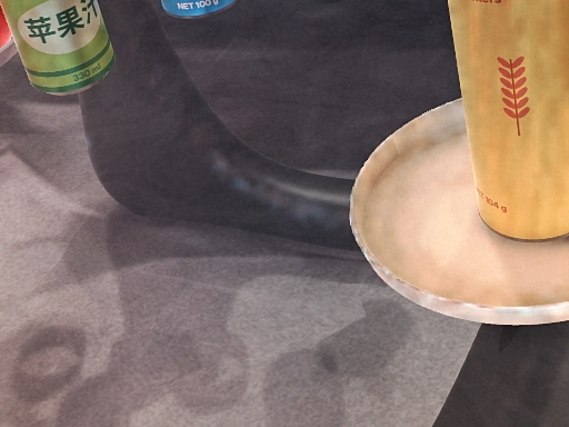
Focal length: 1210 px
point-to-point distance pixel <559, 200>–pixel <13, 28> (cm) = 42.5
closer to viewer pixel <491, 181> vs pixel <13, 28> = pixel <491, 181>
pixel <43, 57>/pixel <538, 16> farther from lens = pixel <43, 57>
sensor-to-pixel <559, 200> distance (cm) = 64.6
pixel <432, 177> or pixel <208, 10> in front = pixel <432, 177>
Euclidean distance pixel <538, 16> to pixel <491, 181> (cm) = 10.8
